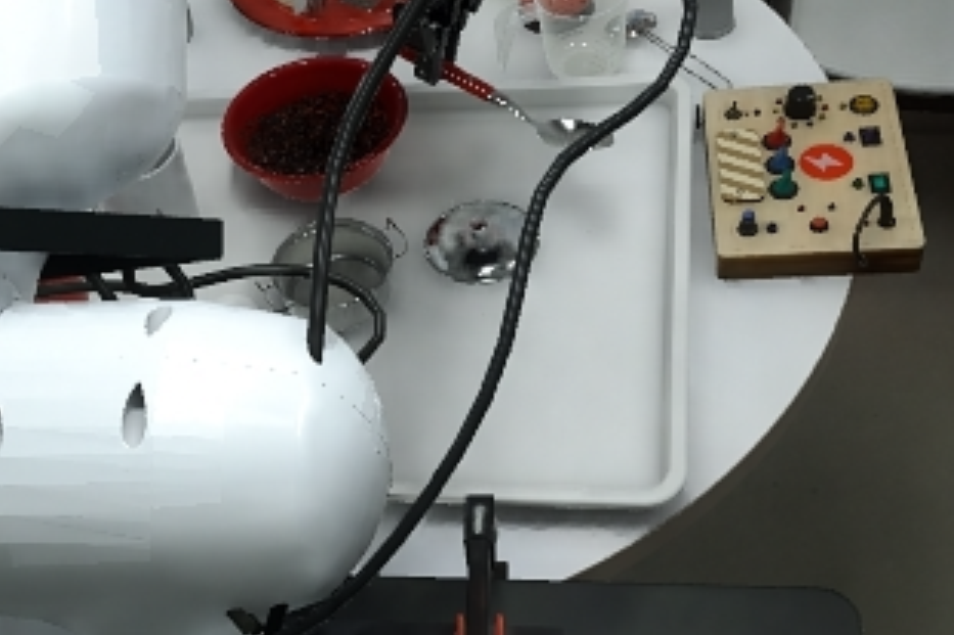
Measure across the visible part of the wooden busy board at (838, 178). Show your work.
Real size ≈ 15.1 cm
Edges: (709, 188), (910, 173)
Size in pixels = √((910 - 709)² + (188 - 173)²) = 202 px
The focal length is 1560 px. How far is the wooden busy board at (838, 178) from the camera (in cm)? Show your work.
Depth = focal length · real size / size in pixels = 1560 · 15.1 / 202 = 116.6 cm
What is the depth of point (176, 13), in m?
0.542
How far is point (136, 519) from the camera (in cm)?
48.3
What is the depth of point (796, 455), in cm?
196.1
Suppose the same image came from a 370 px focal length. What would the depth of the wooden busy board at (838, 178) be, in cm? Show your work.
Depth = focal length · real size / size in pixels = 370 · 15.1 / 202 = 27.7 cm
